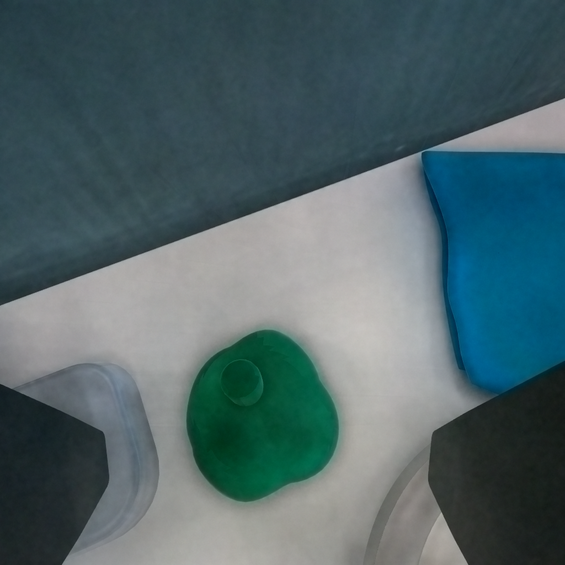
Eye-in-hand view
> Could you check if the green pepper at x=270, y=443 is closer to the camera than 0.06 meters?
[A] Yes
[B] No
[B] No
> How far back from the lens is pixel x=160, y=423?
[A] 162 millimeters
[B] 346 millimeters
[A] 162 millimeters
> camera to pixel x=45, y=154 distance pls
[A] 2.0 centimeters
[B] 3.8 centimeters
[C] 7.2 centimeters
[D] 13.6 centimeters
[D] 13.6 centimeters
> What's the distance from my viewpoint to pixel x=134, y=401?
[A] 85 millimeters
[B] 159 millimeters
[B] 159 millimeters
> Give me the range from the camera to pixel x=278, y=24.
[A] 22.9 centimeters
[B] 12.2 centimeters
[B] 12.2 centimeters
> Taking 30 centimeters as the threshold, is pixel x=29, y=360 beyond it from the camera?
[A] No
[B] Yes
[A] No
